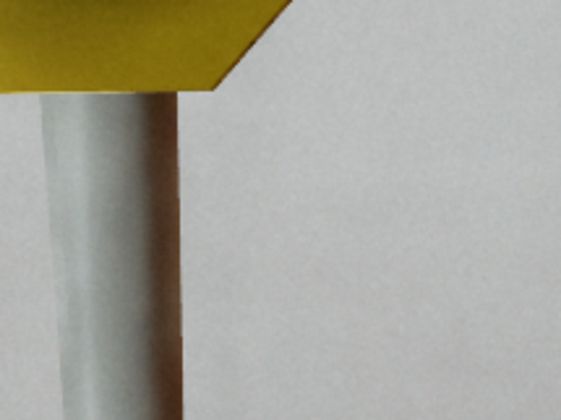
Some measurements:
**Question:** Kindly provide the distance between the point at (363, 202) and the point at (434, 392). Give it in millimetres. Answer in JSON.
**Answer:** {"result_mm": 78}

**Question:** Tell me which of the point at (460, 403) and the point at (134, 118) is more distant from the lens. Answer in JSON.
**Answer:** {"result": "point at (460, 403)"}

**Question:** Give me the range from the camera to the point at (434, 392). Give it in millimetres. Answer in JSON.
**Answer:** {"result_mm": 535}

